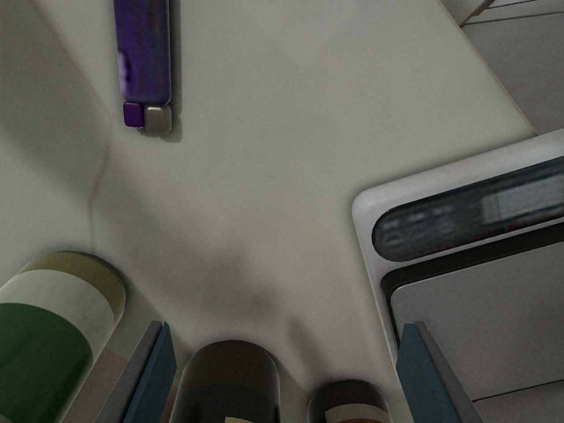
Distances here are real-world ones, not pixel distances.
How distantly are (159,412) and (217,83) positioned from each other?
0.146 meters

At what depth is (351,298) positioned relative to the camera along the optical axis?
0.241 meters

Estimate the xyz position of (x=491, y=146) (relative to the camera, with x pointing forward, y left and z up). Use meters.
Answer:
(0.198, -0.118, 0.036)

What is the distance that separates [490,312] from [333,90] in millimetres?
159

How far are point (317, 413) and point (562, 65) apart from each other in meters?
0.536

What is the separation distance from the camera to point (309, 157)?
197mm

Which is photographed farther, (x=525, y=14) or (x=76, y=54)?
(x=525, y=14)

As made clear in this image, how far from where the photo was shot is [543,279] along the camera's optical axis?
0.653 ft

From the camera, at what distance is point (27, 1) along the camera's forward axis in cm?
16.2

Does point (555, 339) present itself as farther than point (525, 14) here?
No

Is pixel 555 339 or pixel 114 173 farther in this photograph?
pixel 555 339

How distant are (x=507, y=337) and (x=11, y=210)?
309mm

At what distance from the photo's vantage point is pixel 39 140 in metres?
0.189

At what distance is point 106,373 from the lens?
0.791 feet

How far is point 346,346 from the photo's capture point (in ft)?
0.854

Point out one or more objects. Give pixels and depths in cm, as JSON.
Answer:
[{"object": "purple lighter", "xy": [151, 87], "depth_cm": 16.9}]

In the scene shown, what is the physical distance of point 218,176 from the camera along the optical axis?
20.1cm

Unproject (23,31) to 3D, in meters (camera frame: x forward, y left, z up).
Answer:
(0.167, 0.123, 0.086)
